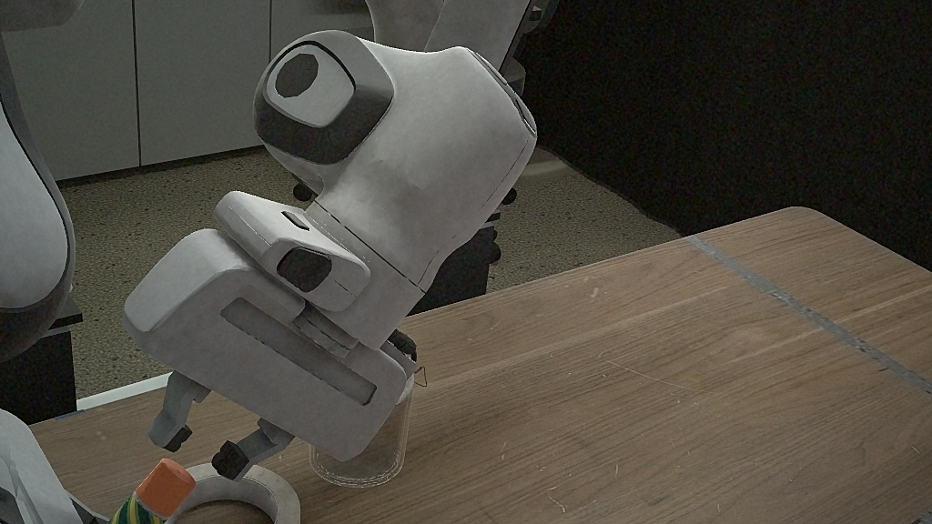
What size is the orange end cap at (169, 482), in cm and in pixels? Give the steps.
Real span ≈ 3.3 cm
Edge pixels: (149, 507), (183, 467)
Apparent span = √((183 - 149)² + (507 - 467)²) = 52 px
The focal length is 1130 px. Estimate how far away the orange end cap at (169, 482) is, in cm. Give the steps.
Depth = focal length × real span / apparent span = 1130 × 3.3 / 52 = 71.7 cm
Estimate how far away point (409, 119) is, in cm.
65.7
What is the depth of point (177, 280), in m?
0.609
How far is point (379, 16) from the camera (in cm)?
117.5
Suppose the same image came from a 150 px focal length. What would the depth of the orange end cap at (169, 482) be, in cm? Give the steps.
Depth = focal length × real span / apparent span = 150 × 3.3 / 52 = 9.5 cm
